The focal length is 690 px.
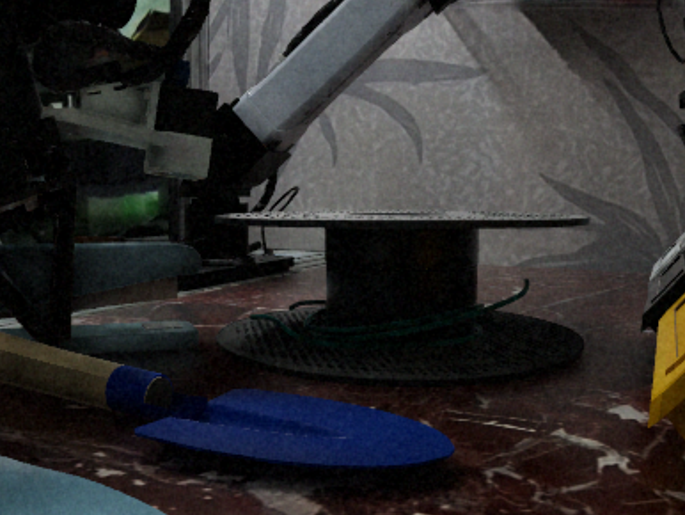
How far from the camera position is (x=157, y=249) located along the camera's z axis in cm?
33.4

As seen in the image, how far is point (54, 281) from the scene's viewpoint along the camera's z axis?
0.29 m

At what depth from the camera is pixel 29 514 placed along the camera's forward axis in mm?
144

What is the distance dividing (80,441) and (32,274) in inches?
5.32

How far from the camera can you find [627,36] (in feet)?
2.54

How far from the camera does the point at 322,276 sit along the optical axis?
2.238ft

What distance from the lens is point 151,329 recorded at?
34.3cm

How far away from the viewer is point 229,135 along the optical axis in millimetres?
607

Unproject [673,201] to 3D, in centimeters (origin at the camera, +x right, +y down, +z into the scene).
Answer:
(39.8, -6.7, 76.8)

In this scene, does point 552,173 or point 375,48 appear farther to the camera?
point 552,173

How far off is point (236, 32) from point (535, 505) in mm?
940

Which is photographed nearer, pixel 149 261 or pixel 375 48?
pixel 149 261

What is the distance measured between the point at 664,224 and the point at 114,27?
663mm

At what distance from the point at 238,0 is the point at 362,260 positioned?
0.77 metres

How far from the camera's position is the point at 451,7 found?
0.86 meters

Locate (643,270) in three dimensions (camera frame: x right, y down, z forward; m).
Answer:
(0.365, 0.015, 0.788)

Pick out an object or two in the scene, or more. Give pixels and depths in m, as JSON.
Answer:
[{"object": "blue trowel", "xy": [228, 421], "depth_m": 0.222}]
